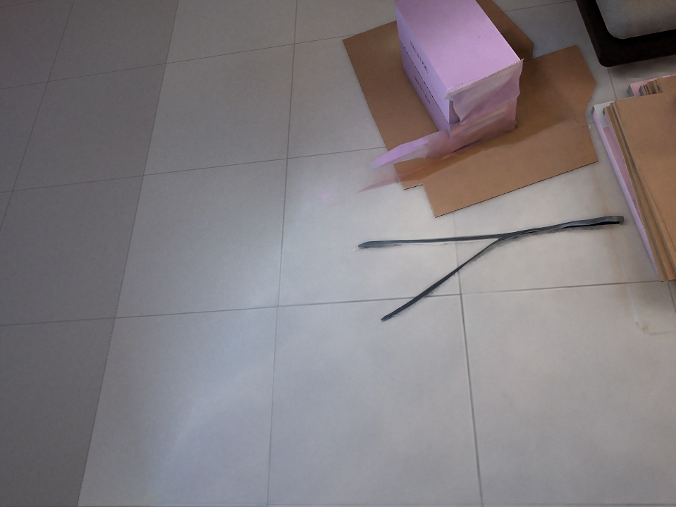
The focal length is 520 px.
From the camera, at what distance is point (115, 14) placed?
1760 millimetres

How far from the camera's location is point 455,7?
1.158m

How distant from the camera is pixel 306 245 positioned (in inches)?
48.38

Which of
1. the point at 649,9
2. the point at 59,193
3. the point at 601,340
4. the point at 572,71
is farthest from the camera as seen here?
the point at 59,193

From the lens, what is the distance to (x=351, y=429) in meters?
1.030

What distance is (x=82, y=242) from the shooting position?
1.379 metres

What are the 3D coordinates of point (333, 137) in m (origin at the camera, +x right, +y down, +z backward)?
(-0.010, -0.299, -1.347)

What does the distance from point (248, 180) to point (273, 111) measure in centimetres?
22.2

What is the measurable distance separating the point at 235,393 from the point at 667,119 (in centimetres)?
107.7

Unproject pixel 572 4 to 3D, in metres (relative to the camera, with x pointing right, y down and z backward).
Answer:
(0.621, -0.659, -1.362)

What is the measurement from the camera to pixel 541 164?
3.869 feet

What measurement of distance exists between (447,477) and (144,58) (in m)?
1.459

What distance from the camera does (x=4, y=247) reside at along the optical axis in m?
1.428

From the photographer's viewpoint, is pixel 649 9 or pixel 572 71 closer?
pixel 649 9

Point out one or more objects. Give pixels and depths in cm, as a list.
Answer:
- pink box (471, 64): 108.1 cm
- dark grey strap (400, 309): 110.6 cm

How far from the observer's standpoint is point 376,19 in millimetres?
1493

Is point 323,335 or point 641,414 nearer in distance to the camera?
point 641,414

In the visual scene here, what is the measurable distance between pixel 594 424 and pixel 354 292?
534mm
